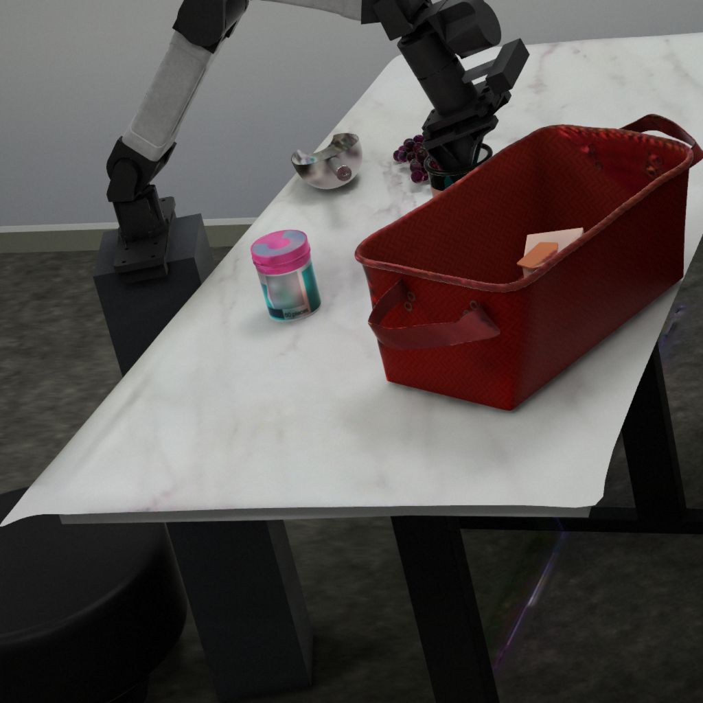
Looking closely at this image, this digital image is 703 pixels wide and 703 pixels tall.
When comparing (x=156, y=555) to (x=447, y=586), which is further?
(x=156, y=555)

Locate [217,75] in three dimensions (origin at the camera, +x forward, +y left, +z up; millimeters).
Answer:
(4755, 266, 550)

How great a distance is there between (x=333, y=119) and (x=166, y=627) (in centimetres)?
146.9

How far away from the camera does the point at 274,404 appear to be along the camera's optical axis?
2773 mm

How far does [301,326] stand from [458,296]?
39.5 cm

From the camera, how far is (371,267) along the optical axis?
2658 millimetres

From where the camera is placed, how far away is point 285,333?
292.7cm

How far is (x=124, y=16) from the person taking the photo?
476.0cm

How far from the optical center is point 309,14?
4610mm

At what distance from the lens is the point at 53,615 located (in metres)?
3.431

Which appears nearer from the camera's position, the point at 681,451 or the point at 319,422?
the point at 319,422

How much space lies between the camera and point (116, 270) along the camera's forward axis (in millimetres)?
3165

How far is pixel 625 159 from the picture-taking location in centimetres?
282.0

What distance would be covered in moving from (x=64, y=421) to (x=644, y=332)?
1.899m

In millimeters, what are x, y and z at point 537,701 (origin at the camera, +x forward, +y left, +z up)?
(3371, -263, -494)

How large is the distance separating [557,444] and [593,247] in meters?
0.226

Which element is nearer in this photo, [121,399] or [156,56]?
[121,399]

